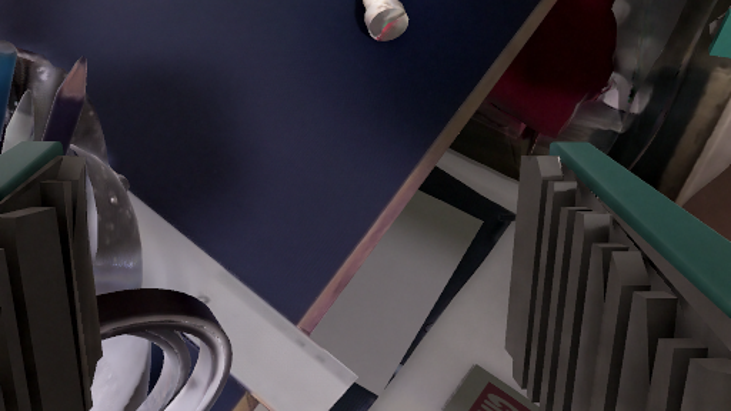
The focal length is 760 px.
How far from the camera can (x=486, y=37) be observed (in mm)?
413

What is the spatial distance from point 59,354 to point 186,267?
0.870 feet

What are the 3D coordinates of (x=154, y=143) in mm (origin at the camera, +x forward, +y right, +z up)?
(364, -101, 30)

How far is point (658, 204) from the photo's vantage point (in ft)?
0.201

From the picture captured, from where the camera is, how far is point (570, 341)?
0.062 m

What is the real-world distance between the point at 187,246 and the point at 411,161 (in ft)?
0.368

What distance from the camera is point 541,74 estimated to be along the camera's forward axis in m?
0.808

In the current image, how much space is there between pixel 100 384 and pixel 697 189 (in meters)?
0.697

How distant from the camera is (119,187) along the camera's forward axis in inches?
9.19

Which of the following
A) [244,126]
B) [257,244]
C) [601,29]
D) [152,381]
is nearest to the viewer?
[152,381]

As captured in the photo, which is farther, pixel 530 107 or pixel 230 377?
pixel 530 107

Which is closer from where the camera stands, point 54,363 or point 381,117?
point 54,363

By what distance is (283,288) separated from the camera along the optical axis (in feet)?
1.059

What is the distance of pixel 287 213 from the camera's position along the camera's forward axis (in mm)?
345

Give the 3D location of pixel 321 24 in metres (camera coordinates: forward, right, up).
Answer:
(0.414, -0.024, 0.099)

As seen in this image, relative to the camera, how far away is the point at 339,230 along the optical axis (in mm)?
340

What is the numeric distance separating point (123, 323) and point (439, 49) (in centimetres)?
26.9
